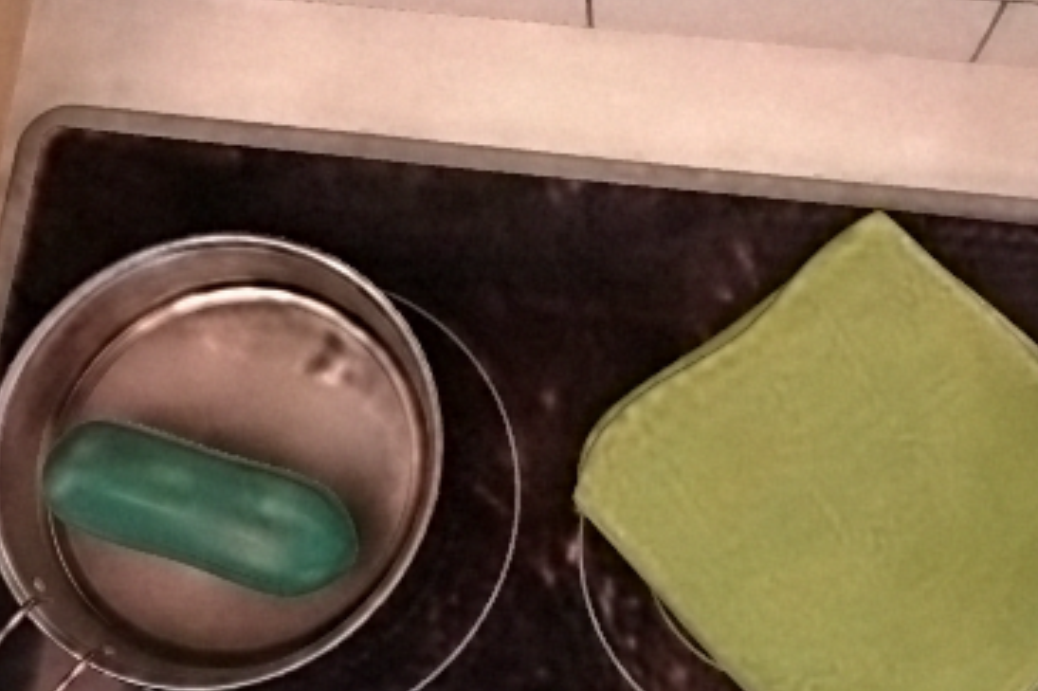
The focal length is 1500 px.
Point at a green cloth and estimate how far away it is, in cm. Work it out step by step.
Location: (883, 541)
Endpoints: (717, 662), (1034, 344)
Apparent size = √((1034 - 717)² + (662 - 344)²) = 449 px
True size ≈ 10.6 cm
Depth = focal length × true size / apparent size = 1500 × 10.6 / 449 = 35.4 cm
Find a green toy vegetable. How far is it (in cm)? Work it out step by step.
Location: (291, 538)
Endpoints: (46, 456), (354, 557)
Apparent size = √((354 - 46)² + (557 - 456)²) = 324 px
True size ≈ 7.1 cm
Depth = focal length × true size / apparent size = 1500 × 7.1 / 324 = 32.9 cm
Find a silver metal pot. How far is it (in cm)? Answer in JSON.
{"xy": [311, 388], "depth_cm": 35.7}
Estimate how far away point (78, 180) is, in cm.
37.2
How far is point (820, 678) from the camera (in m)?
0.33
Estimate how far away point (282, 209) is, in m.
0.37
